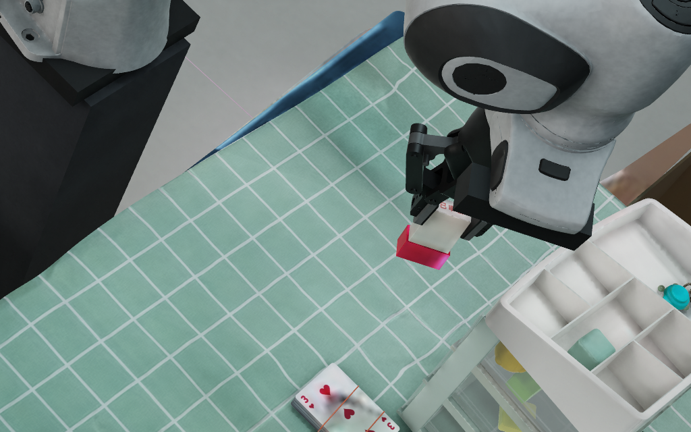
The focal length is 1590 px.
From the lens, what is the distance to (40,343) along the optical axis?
133.2cm

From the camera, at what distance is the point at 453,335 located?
58.76 inches

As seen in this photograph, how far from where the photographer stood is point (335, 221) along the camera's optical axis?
1.52 meters

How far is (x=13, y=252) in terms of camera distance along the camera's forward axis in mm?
1720

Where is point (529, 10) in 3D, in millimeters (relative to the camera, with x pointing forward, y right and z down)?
(920, 106, -119)

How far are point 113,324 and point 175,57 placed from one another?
32.7 cm

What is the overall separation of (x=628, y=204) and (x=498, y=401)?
891 mm

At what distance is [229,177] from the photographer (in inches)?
59.14

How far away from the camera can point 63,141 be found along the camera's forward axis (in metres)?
1.55

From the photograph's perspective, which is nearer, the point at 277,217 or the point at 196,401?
the point at 196,401

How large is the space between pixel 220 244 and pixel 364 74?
287 millimetres

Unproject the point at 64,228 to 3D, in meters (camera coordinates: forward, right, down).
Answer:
(1.712, -0.303, 0.013)

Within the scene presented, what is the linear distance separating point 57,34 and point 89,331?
11.45 inches

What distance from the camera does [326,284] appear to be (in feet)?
4.83

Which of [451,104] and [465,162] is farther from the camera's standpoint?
[451,104]

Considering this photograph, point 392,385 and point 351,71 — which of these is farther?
point 351,71

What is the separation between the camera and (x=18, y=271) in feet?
5.69

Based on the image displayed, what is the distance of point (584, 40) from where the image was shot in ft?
3.05

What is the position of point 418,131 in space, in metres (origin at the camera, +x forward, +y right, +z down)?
(1.128, 0.052, -0.060)

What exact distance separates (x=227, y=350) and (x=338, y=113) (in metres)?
0.32

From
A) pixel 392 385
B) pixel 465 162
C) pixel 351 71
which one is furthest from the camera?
pixel 351 71

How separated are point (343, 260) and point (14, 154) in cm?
37.3

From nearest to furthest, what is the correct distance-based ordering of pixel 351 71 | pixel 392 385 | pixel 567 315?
pixel 567 315 < pixel 392 385 < pixel 351 71
